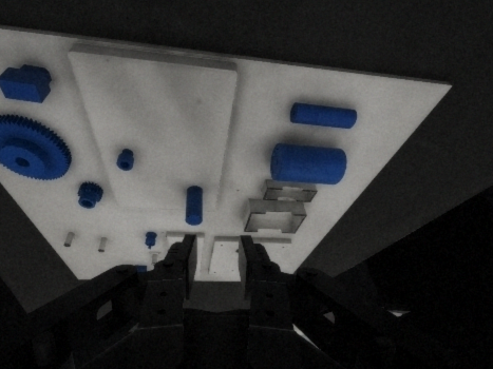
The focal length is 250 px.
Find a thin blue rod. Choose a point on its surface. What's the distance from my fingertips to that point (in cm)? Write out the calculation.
Where the fingertips would meet: pixel (217, 254), depth ≈ 15.2 cm
Thin blue rod: pixel (311, 117), depth ≈ 19.4 cm
Forward = object depth − fingertip depth = 19.4 − 15.2 = 4.2 cm
Right of the fingertips ≈ 7.2 cm
Down from the fingertips ≈ -9.9 cm
Distance = √(forward² + right² + down²) = √(4.2² + 7.2² + (-9.9)²) = 12.9 cm
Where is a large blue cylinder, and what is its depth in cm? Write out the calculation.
Position in the image: (305, 166)
Opposite edges: (270, 161), (346, 166)
Size in pixels = √((346 − 270)² + (166 − 161)²) = 76 px
Actual size ≈ 6.5 cm
Depth = focal length × actual size ÷ size in pixels = 250 × 6.5 ÷ 76 = 21.4 cm
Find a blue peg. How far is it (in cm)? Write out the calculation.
Position in the image: (196, 191)
Opposite edges: (193, 185), (193, 225)
Size in pixels = 225 − 185 = 40 px
Actual size ≈ 4.0 cm
Depth = focal length × actual size ÷ size in pixels = 250 × 4.0 ÷ 40 = 25.0 cm
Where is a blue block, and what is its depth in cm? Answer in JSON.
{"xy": [37, 79], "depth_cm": 15.9}
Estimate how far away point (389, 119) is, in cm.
21.5
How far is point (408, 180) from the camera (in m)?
0.29
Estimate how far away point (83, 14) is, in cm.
15.5
